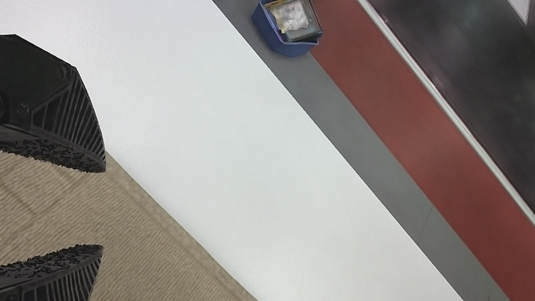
Which way in the onboard image, up or down, gets the tool pointing at the point at x=203, y=145?
Answer:
Go up.
What forward distance along the approach axis separates the fingertips from the point at x=166, y=259? [millimetres]
Answer:
Roughly 112 mm ahead of the tips.
the move, not forward, that aims the claw at the point at x=313, y=279? [millimetres]
Answer:
Approximately 92 mm to the right and 57 mm down.
Vertical offset of the point at x=166, y=259 w.r.t. gripper axis, gripper frame. [millimetres]
Answer:
33 mm down in the wrist view.
How far does the point at x=313, y=279 lie from the point of view of this shot? [millimetres]
Answer:
It's about 384 mm away.
